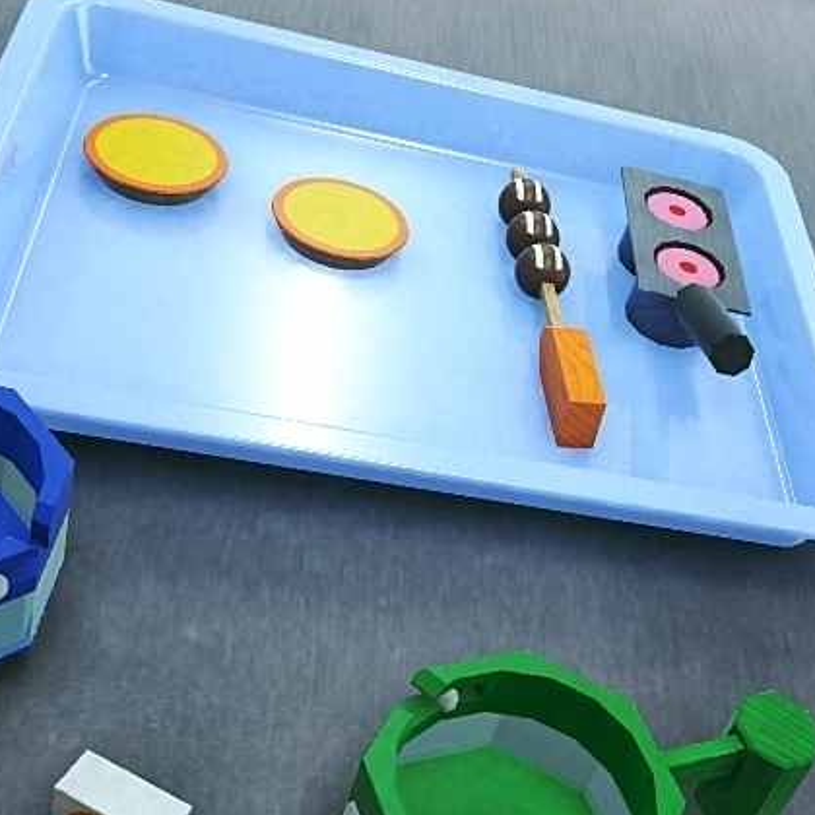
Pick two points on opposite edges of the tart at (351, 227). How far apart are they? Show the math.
Real size ≈ 5.4 cm
Edge pixels: (271, 201), (403, 245)
Size in the image = √((403 − 271)² + (245 − 201)²) = 139 px
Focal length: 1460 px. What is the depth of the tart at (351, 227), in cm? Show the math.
Depth = focal length × real size ÷ size in the image = 1460 × 5.4 ÷ 139 = 56.7 cm
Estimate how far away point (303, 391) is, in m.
0.516
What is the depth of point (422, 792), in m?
0.393
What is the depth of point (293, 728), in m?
0.412
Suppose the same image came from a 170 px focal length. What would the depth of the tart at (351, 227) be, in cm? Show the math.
Depth = focal length × real size ÷ size in the image = 170 × 5.4 ÷ 139 = 6.6 cm
